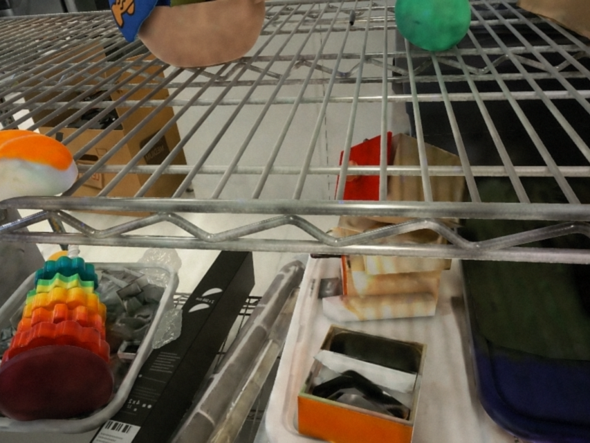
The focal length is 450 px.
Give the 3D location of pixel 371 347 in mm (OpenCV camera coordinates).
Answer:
(99, 163, 583)

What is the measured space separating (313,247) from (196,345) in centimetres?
61.6

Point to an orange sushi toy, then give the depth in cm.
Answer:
[0, 163], 21.6 cm

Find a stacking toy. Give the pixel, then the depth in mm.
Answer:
[80,372], 630 mm

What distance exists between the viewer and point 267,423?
557mm

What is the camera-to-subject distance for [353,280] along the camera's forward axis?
2.194 ft

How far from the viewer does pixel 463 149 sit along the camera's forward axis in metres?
0.235

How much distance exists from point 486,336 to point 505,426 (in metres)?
0.107

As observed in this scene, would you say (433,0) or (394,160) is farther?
(394,160)

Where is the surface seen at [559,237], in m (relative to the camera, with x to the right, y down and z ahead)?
(0.407, 0.024, 0.689)

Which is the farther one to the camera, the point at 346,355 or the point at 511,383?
the point at 346,355

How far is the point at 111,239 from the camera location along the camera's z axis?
0.231 m

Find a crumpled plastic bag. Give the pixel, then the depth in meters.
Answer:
(165,328), 0.752 meters

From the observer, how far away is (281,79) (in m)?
0.357

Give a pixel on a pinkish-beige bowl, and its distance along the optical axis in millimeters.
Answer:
(196,36), 363 millimeters

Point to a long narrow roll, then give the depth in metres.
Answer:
(241, 402), 0.732 metres

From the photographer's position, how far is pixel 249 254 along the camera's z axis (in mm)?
944

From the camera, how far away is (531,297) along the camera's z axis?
0.597 meters

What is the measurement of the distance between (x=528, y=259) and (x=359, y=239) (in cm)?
7.4

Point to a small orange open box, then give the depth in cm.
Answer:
[339, 422], 51.0 cm

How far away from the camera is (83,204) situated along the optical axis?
218mm

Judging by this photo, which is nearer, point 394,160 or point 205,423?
point 394,160

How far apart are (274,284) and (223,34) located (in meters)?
0.637
